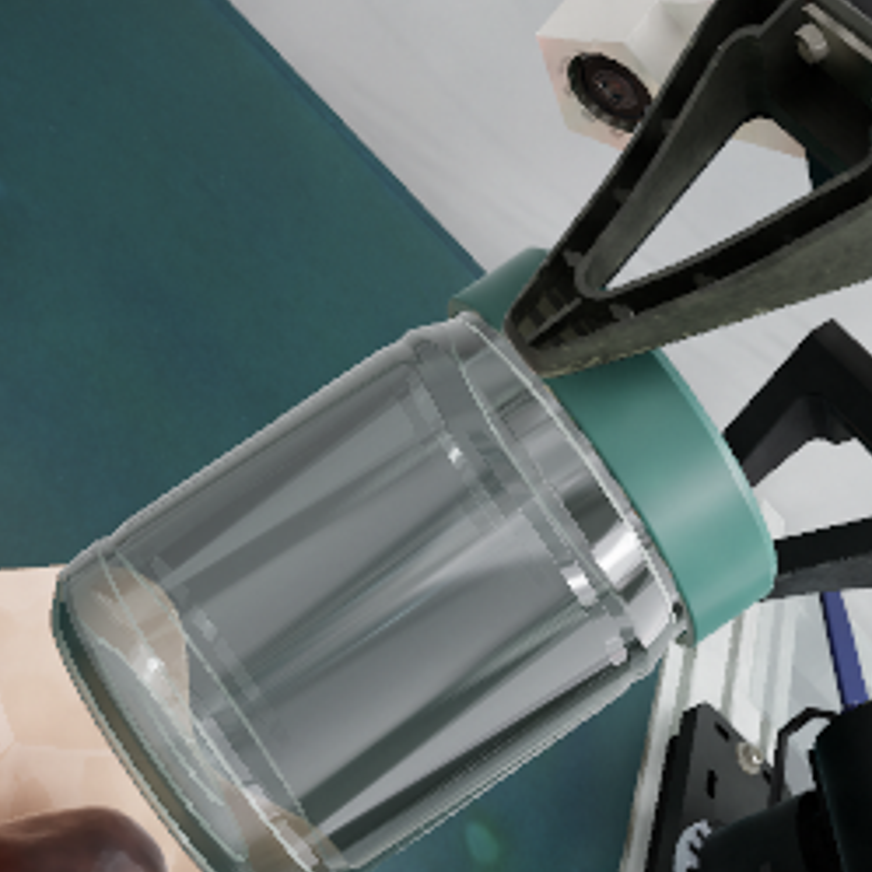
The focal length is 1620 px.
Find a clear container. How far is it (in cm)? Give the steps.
Location: (499, 607)
Opposite edges: (129, 779), (596, 455)
Size in the image = √((596 - 129)² + (779 - 455)²) = 568 px
True size ≈ 8.8 cm
Distance = focal length × true size / size in the image = 1620 × 8.8 / 568 = 25.1 cm
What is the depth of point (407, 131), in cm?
85.7
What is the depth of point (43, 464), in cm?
54.1
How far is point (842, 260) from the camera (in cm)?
24.1
